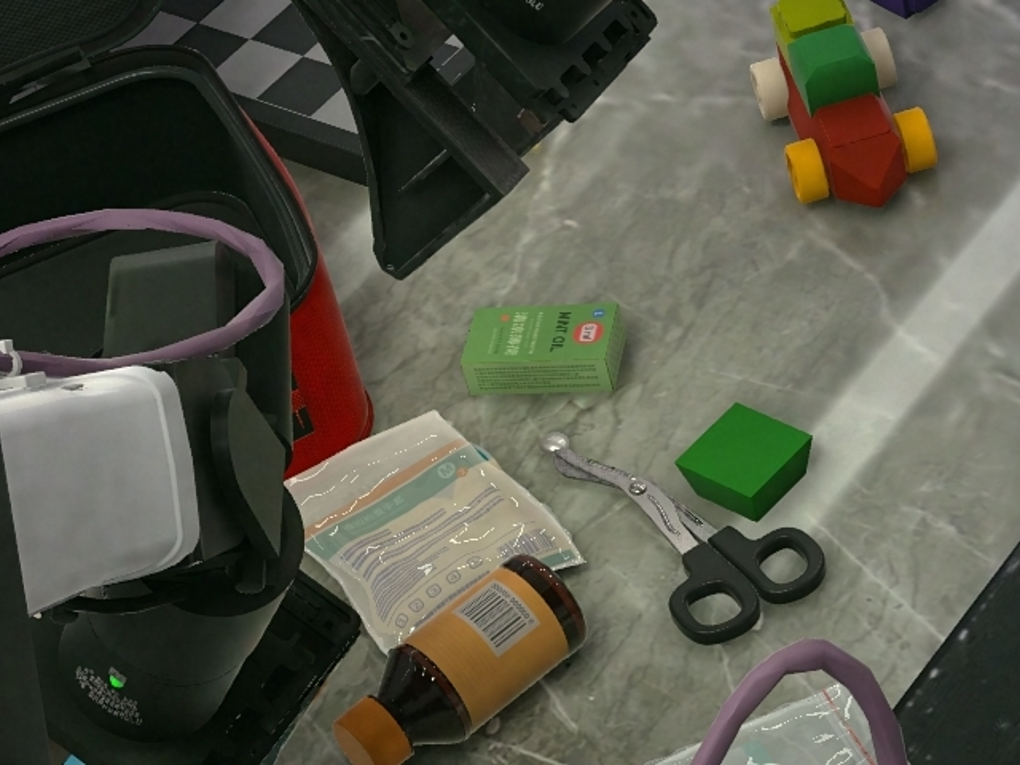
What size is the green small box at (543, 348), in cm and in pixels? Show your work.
Real size ~ 6.8 cm
Edge pixels: (464, 351), (624, 346)
Apparent size = sqrt((624 - 464)**2 + (351 - 346)**2) = 160 px
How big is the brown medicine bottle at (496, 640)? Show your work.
Real size ~ 8.2 cm
Edge pixels: (395, 720), (565, 586)
Apparent size = sqrt((565 - 395)**2 + (720 - 586)**2) = 216 px
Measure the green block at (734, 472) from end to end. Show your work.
Real size ~ 4.3 cm
Edge pixels: (707, 500), (784, 423)
Apparent size = sqrt((784 - 707)**2 + (500 - 423)**2) = 109 px
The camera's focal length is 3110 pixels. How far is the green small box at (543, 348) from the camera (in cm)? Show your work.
Distance = focal length * real size / apparent size = 3110 * 6.8 / 160 = 132.2 cm
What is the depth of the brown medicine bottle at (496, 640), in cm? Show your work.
Distance = focal length * real size / apparent size = 3110 * 8.2 / 216 = 118.1 cm
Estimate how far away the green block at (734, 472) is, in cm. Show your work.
Distance = focal length * real size / apparent size = 3110 * 4.3 / 109 = 122.7 cm
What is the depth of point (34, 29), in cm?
140.8
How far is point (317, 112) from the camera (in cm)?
146.2
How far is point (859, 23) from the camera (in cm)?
145.7
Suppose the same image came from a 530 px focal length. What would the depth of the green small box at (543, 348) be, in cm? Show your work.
Distance = focal length * real size / apparent size = 530 * 6.8 / 160 = 22.5 cm
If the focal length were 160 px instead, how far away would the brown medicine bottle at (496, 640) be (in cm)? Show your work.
Distance = focal length * real size / apparent size = 160 * 8.2 / 216 = 6.1 cm
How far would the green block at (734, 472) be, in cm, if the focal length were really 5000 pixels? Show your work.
Distance = focal length * real size / apparent size = 5000 * 4.3 / 109 = 197.2 cm
